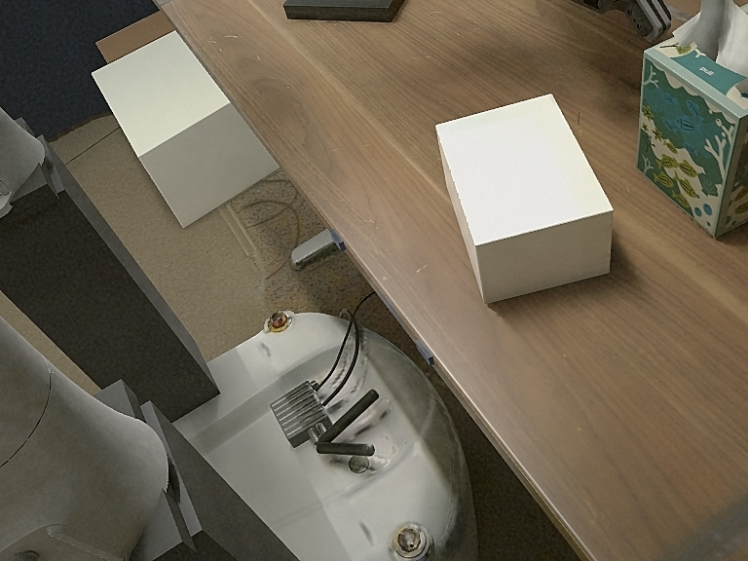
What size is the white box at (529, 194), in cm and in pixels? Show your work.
True span ≈ 17.4 cm
Edge pixels: (505, 106), (554, 286)
Apparent span = √((554 − 505)² + (286 − 106)²) = 187 px
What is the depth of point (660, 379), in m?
0.538
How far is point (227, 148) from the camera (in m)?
2.020
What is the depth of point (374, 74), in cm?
86.5
